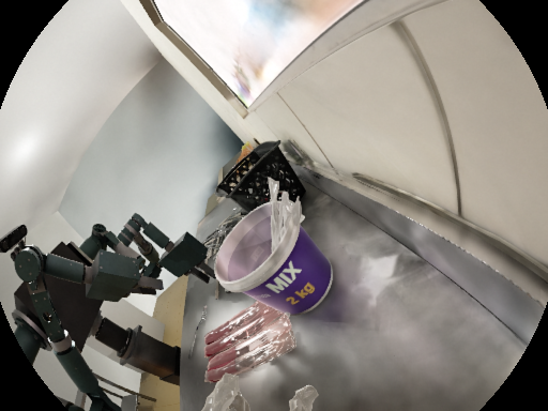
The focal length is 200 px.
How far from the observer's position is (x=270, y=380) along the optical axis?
0.268 meters

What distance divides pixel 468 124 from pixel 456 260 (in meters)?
0.168

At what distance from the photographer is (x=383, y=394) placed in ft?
0.497

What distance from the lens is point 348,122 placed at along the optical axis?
0.249 metres

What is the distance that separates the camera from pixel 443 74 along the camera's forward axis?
0.079m

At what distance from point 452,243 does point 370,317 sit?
17.3 cm

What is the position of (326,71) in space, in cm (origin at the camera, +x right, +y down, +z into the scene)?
(6.2, -15.7, 19.2)

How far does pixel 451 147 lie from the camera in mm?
119

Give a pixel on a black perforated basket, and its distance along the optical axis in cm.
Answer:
(264, 168), 57.6 cm

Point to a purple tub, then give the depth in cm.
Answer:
(306, 279), 31.1 cm

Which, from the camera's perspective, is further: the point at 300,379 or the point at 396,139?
the point at 300,379

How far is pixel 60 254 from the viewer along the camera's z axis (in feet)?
1.305

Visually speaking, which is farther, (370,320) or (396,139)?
(370,320)

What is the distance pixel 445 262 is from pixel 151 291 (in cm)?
56.1

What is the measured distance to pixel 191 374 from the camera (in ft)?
1.226

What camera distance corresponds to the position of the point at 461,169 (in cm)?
12.1

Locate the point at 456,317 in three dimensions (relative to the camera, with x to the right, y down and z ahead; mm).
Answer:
(248, 152, 159)

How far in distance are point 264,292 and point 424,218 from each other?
25.6cm

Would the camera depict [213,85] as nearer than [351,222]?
No
